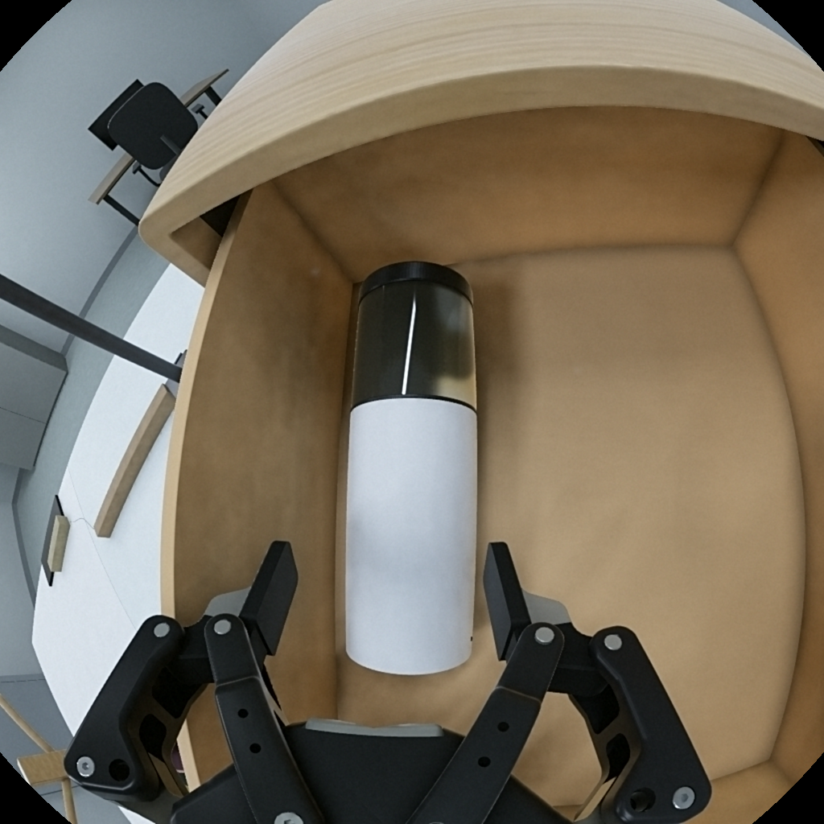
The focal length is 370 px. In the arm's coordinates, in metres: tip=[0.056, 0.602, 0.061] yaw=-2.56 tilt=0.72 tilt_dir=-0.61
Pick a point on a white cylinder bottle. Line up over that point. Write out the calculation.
White cylinder bottle: at (432, 500)
Going straight down, the gripper lands at: (429, 541)
Gap right in the picture ≈ 0.016 m
Gap up in the picture ≈ 0.019 m
Picture right, in the arm's axes = (cos(yaw), sin(yaw)) = (cos(-2.56), sin(-2.56)) = (-0.836, -0.549)
Picture up, in the arm's axes = (-sin(yaw), cos(yaw)) = (0.549, -0.836)
Move = gap right * picture right + gap up * picture up = 0.016 * (-0.836, -0.549) + 0.019 * (0.549, -0.836) = (-0.003, -0.025) m
New position = tip + move = (0.056, 0.602) + (-0.003, -0.025) = (0.053, 0.577) m
Distance to move = sqrt((-0.003)^2 + (-0.025)^2) = 0.025 m
Lined up before moving (within 0.02 m)? 0.025 >= 0.02, so no
